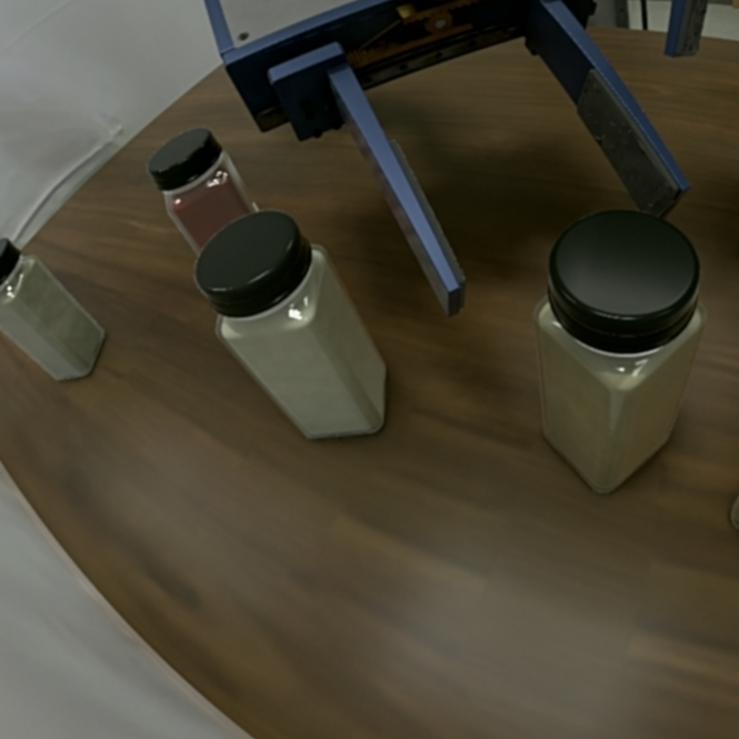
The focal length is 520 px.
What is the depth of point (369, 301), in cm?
28.2
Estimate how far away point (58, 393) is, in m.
0.31
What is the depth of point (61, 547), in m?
0.23
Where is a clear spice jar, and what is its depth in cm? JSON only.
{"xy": [322, 373], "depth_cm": 19.0}
